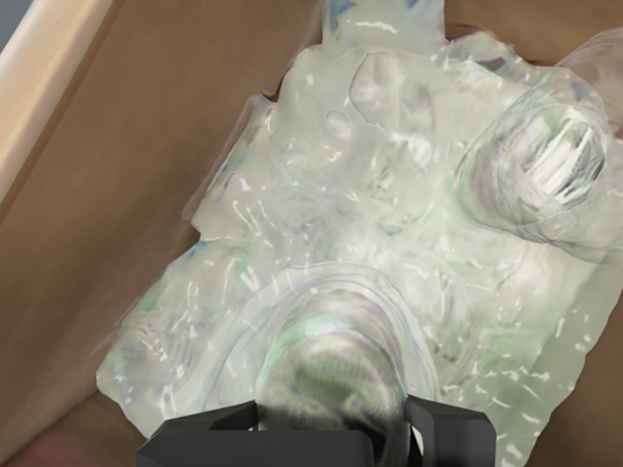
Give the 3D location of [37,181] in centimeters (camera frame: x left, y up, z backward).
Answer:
(12.9, 2.4, -19.9)

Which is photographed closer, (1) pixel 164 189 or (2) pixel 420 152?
(1) pixel 164 189

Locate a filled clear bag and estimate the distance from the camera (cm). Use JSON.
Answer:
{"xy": [619, 99], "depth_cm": 29.2}

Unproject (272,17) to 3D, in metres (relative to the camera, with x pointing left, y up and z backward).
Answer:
(0.029, 0.181, -0.337)

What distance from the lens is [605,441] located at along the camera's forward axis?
0.924 feet

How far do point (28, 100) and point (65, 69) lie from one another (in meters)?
0.035

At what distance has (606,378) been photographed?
1.027 ft

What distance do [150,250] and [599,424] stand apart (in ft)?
1.396

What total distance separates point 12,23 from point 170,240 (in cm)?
123.3

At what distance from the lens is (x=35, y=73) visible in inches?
8.98

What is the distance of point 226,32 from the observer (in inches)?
11.08

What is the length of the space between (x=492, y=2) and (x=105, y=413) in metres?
0.570

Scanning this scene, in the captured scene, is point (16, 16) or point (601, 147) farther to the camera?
point (16, 16)

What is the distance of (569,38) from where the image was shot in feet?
1.124

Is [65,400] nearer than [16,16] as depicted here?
Yes

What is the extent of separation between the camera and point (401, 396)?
0.153 metres

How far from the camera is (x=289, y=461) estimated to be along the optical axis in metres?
0.106

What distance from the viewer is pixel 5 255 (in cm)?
20.5
